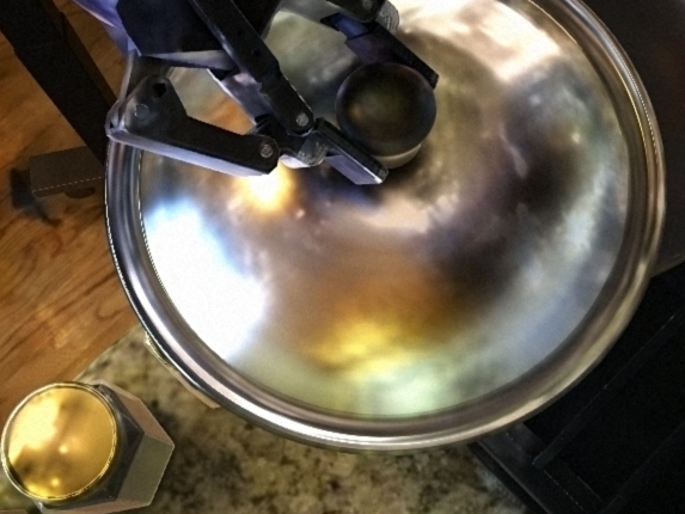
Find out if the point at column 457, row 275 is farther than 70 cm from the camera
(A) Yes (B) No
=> B
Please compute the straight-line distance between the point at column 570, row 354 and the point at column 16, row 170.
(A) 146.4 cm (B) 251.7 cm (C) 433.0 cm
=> A
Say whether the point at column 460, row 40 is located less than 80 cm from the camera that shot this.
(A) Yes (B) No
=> A
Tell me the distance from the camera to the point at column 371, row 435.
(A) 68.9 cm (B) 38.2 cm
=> B
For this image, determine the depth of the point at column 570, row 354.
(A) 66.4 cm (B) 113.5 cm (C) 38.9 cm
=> C
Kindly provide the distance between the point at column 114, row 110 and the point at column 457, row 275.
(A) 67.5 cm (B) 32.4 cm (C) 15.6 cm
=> C
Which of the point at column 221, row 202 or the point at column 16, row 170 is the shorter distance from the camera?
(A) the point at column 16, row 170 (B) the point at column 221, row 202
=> B
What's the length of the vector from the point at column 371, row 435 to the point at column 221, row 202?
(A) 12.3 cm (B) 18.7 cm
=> A
